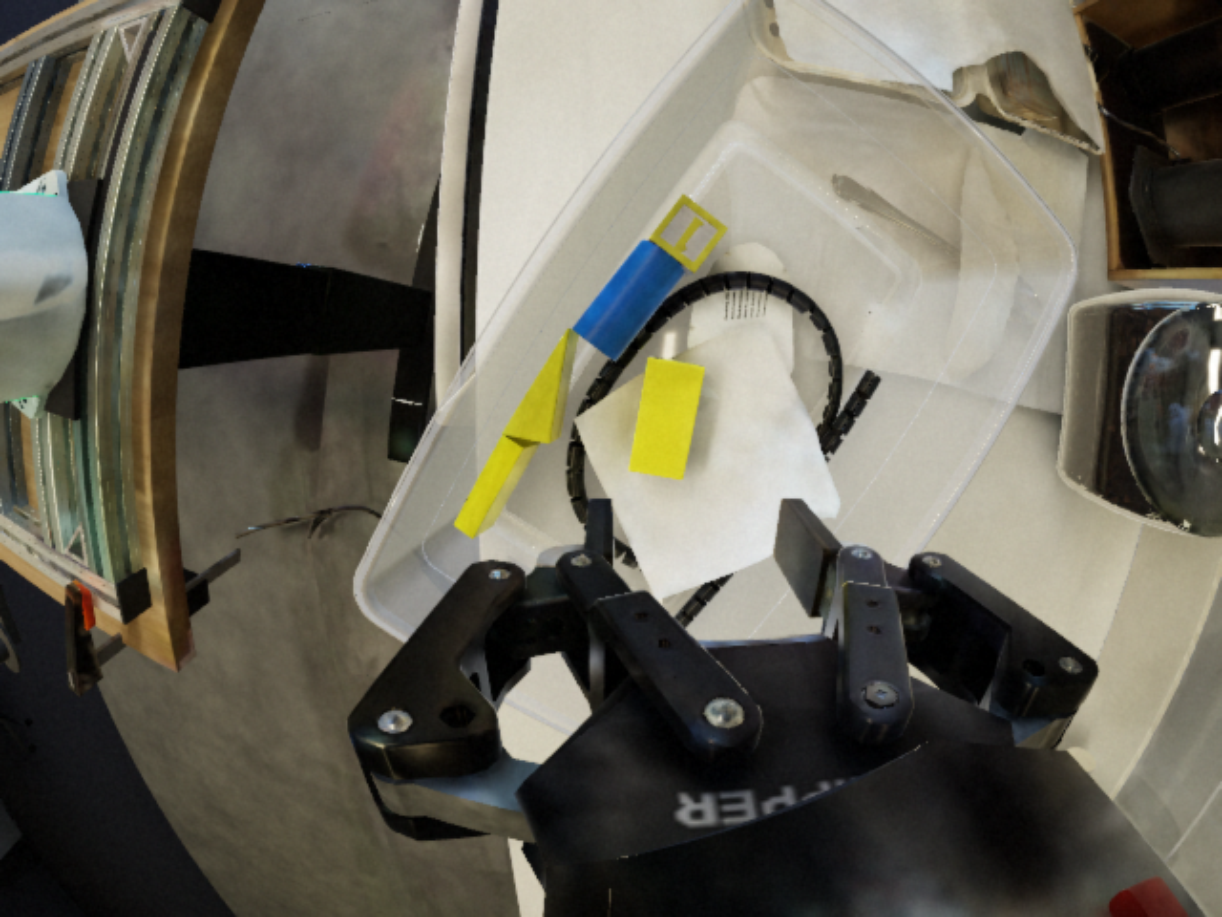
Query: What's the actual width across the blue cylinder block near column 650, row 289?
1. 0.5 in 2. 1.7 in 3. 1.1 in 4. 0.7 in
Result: 3
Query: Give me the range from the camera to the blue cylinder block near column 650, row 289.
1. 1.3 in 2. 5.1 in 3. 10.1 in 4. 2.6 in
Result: 3
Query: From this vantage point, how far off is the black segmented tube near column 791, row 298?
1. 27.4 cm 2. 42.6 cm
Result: 1
